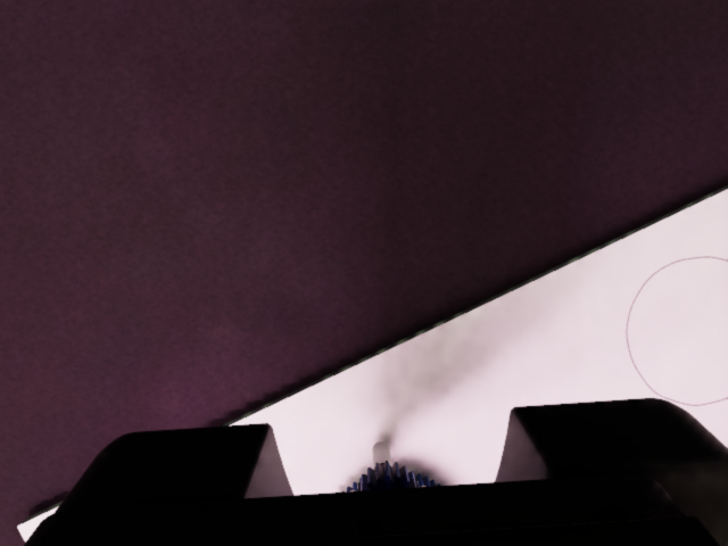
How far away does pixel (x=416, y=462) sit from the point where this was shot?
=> 182 millimetres.
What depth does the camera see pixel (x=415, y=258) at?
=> 184 millimetres.
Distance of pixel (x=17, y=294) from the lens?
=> 184 millimetres.
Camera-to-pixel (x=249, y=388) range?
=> 187 millimetres.
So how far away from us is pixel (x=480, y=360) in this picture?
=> 180 millimetres.
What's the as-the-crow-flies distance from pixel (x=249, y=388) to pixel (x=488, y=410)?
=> 103 millimetres.
